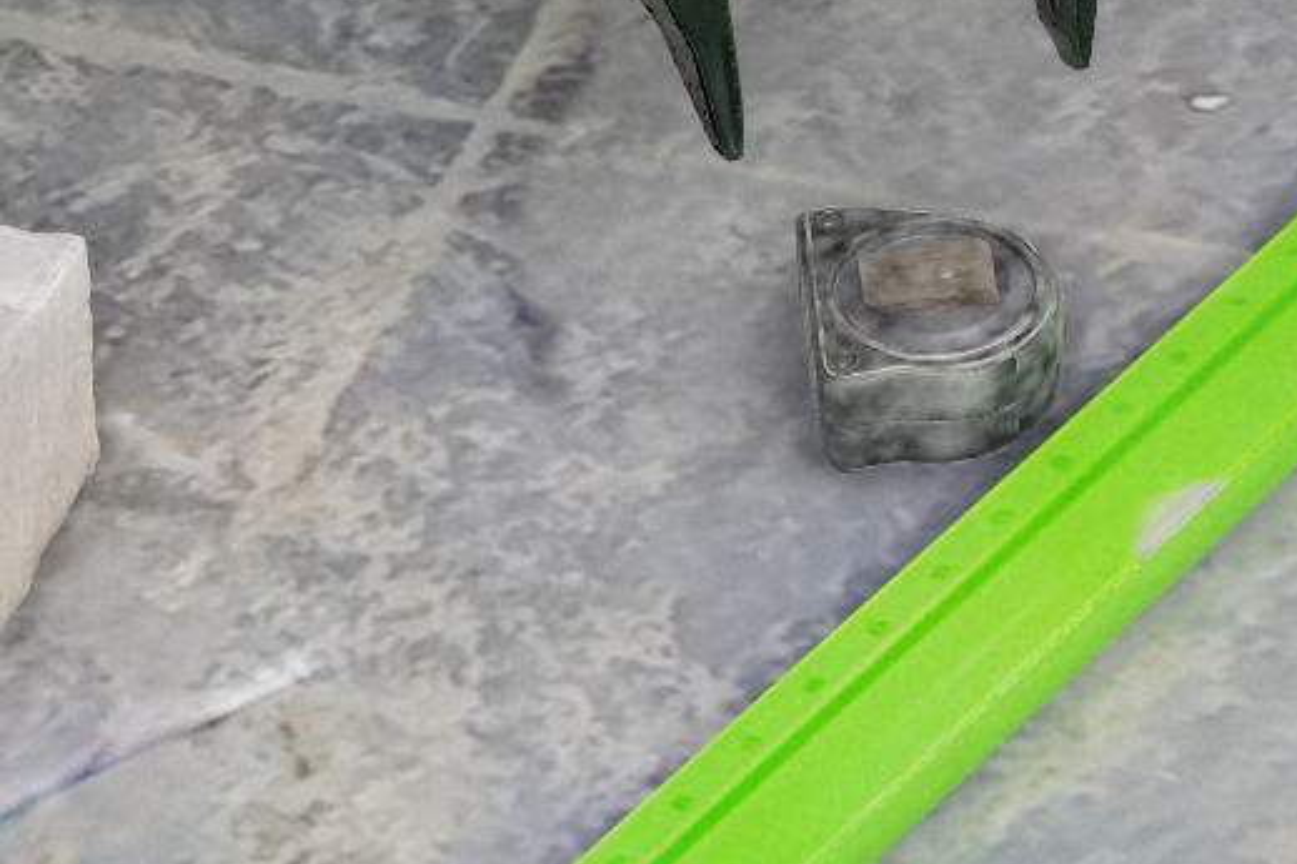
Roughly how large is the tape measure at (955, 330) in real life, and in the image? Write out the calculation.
Physical size ≈ 6.8 cm
Edges: (806, 342), (1066, 322)
Size in the image = √((1066 − 806)² + (342 − 322)²) = 261 px
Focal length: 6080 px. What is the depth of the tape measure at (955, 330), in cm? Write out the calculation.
Distance from the camera = focal length × physical size / size in the image = 6080 × 6.8 / 261 = 158.4 cm
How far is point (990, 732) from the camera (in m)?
1.50
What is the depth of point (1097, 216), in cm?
165.8
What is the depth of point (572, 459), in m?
1.59
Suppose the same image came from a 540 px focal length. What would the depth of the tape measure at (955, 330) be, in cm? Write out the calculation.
Distance from the camera = focal length × physical size / size in the image = 540 × 6.8 / 261 = 14.1 cm
